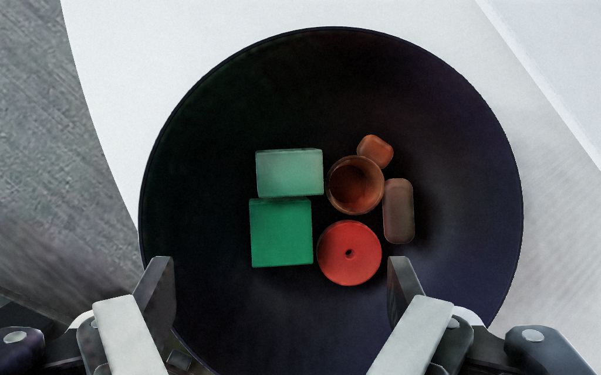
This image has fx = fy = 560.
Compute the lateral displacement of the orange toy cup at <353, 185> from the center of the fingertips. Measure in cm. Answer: 3.5 cm right
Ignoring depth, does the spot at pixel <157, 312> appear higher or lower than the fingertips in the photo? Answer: lower
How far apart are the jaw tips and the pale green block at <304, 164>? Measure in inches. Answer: about 3.6 in
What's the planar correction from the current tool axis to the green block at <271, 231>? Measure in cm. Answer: 0.8 cm left / 2.4 cm down
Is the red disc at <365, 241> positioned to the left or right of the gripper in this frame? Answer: right
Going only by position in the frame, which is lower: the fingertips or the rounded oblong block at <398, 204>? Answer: the fingertips
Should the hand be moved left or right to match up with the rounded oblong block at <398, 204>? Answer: right
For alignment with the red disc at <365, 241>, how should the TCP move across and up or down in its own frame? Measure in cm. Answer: 4.1 cm right / 3.6 cm down
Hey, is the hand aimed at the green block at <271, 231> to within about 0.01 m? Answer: no
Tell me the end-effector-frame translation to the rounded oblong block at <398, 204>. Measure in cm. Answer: 5.6 cm right / 1.3 cm down / 9.7 cm forward
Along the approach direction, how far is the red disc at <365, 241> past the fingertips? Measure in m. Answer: about 0.103 m
